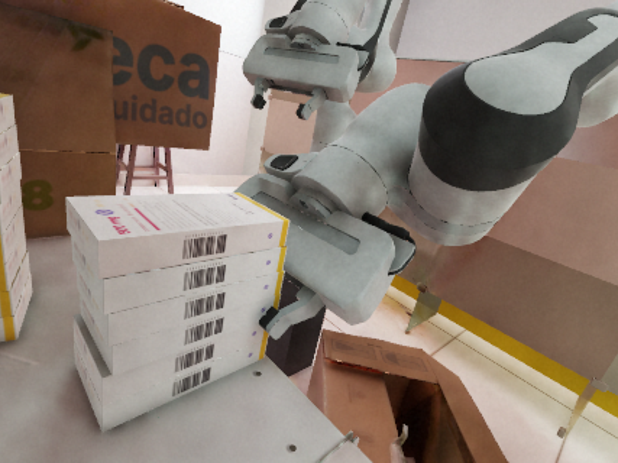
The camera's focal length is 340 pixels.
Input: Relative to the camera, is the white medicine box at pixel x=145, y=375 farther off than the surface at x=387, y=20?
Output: Nope
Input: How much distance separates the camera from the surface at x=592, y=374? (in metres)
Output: 1.006 meters
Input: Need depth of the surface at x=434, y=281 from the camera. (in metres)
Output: 1.341 meters
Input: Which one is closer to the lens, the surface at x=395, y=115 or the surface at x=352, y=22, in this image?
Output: The surface at x=395, y=115
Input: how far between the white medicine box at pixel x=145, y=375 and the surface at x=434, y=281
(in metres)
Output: 1.284 meters
